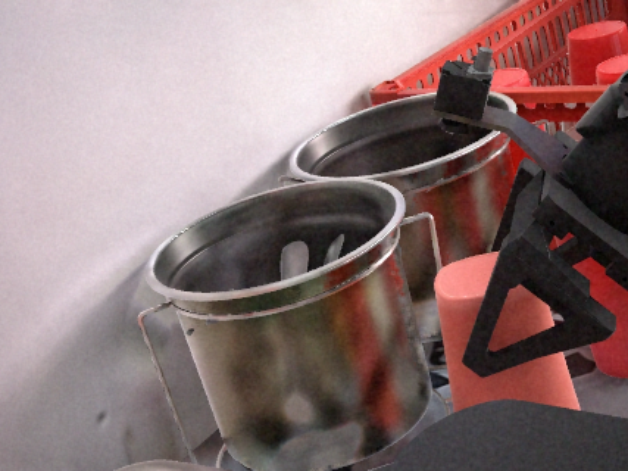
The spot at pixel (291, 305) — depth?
Estimated at 73.1 cm.
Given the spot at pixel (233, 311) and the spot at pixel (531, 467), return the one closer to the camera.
Pretty sure it's the spot at pixel (531, 467).
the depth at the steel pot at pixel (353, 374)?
Estimated at 75.7 cm.
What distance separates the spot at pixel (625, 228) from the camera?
About 65.3 cm from the camera.
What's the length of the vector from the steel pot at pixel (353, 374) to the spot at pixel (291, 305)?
~6.0 cm
